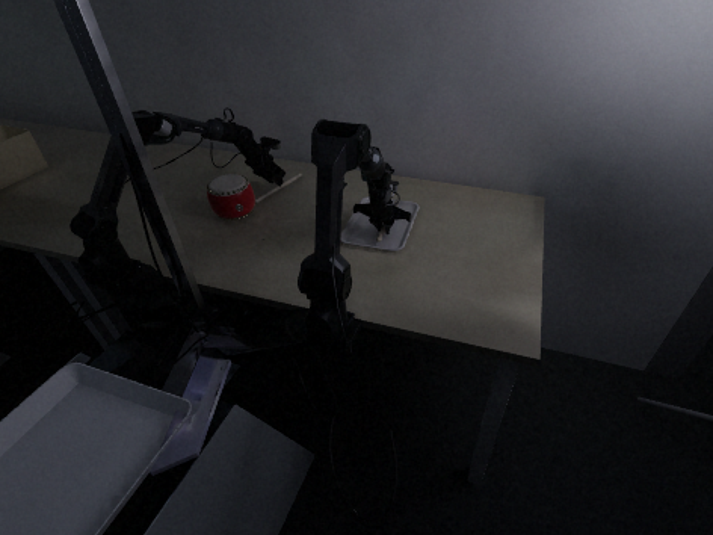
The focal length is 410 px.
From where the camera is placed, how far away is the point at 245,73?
1449mm

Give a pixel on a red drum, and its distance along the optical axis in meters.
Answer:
(230, 188), 1.250 meters

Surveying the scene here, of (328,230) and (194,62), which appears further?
(194,62)

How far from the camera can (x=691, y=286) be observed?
1314 millimetres

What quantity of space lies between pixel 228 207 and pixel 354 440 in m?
0.937

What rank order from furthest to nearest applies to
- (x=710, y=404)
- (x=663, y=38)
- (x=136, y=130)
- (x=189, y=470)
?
1. (x=710, y=404)
2. (x=663, y=38)
3. (x=189, y=470)
4. (x=136, y=130)

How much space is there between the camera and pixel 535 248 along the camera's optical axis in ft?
3.657

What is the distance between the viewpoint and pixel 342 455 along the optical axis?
1.479 m

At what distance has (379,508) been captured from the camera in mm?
1338

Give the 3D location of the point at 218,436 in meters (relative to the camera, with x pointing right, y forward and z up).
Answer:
(-0.251, 0.785, -0.311)

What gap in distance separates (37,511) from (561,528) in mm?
1343

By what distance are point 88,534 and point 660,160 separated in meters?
1.549

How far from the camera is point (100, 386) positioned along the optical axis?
0.852m

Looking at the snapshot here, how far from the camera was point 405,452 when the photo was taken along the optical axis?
1.465m

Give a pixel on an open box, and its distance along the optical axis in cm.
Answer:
[14,150], 155.1 cm

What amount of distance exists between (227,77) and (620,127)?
1311mm

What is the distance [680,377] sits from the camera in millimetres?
1588

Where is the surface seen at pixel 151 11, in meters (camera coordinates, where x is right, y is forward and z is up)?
(-0.691, 1.434, 0.878)

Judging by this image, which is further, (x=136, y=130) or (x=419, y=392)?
(x=419, y=392)
